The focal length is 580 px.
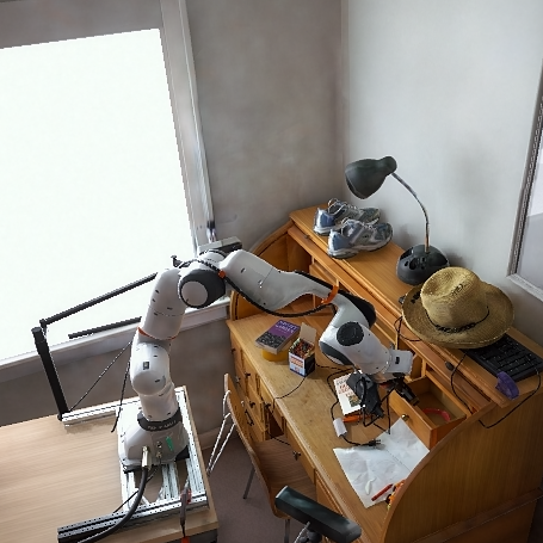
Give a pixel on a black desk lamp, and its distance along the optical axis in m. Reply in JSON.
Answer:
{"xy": [426, 257], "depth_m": 1.829}

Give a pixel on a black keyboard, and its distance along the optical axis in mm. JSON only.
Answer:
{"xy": [517, 363], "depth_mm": 1456}

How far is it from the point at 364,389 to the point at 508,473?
1.552 feet

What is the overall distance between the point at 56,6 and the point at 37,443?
1403mm

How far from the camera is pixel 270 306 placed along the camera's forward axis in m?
1.491

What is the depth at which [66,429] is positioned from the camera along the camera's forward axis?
1988 millimetres

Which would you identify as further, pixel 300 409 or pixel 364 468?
pixel 300 409

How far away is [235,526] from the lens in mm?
2447

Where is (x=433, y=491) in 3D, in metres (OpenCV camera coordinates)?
(0.410, 0.555, 1.466)

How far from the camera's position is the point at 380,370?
146.6cm

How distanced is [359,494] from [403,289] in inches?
24.85

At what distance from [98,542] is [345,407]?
0.866 metres

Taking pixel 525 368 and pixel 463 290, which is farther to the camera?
pixel 463 290

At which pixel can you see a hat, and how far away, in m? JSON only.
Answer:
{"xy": [473, 304], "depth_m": 1.528}

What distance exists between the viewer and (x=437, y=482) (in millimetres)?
1455

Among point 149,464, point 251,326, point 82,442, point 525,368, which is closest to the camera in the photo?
point 525,368

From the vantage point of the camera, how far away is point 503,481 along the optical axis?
1.572 m

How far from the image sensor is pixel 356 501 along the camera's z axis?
5.432 ft

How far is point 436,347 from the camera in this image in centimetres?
158.4

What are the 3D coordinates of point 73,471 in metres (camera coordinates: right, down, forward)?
(-0.625, 0.633, 1.820)
